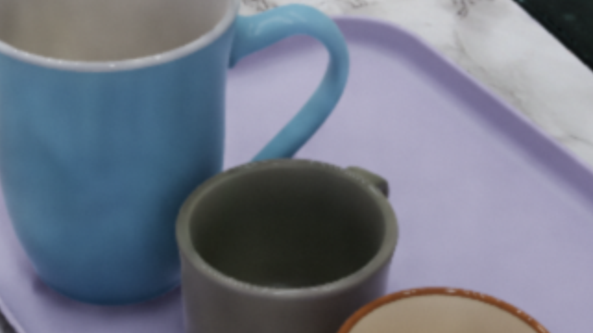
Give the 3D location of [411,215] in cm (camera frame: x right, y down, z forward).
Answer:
(4.2, 1.8, 52.8)

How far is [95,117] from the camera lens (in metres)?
0.42

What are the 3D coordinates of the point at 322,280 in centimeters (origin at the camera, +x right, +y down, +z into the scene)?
(0.9, 3.8, 47.8)

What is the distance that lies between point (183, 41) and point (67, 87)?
75 millimetres

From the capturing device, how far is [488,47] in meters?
0.63

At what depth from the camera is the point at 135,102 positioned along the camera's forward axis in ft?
1.38

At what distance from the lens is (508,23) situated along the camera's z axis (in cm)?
64.9

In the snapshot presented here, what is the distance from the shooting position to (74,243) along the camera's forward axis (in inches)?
17.84

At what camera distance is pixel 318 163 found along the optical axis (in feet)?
1.51

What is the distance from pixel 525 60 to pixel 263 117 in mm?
126

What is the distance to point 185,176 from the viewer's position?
44.9 cm

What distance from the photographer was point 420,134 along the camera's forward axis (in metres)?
0.57

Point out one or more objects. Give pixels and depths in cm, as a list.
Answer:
- grey-green cup (322, 226): 46.7 cm
